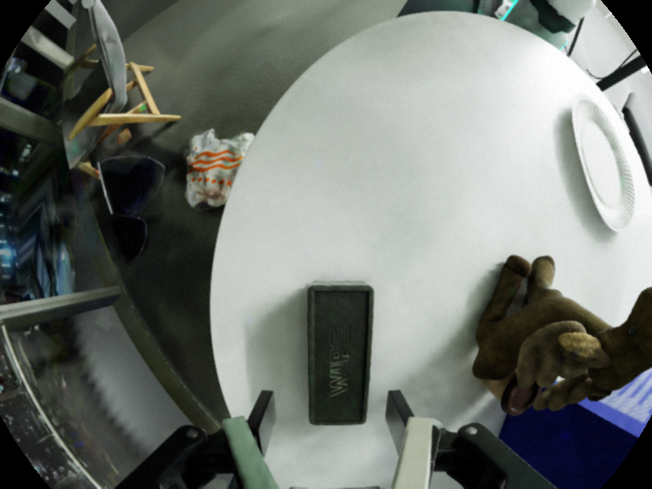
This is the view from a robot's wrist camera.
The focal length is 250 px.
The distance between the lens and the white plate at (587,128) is 21.2 cm.
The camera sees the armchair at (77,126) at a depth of 72.2 cm.
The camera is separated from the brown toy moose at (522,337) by 14.3 cm.
